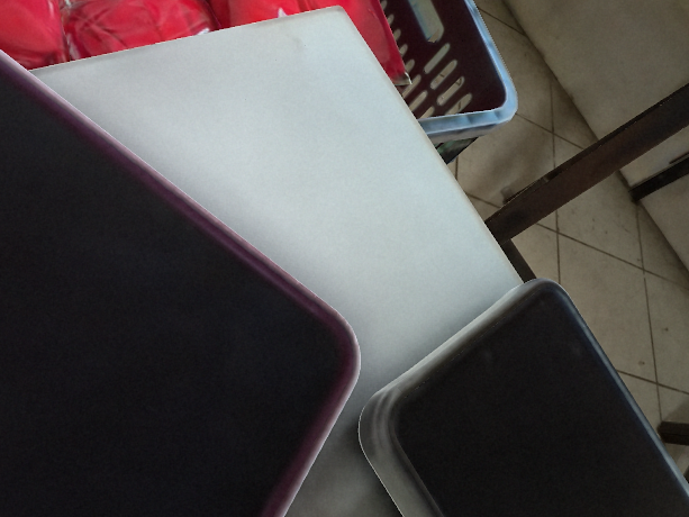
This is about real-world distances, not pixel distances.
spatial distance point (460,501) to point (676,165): 162.1cm
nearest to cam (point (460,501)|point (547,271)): point (460,501)
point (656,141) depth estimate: 74.2cm
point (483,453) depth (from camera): 14.4cm
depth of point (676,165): 150.1cm
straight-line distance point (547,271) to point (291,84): 131.4cm
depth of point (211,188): 15.2cm
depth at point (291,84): 17.7cm
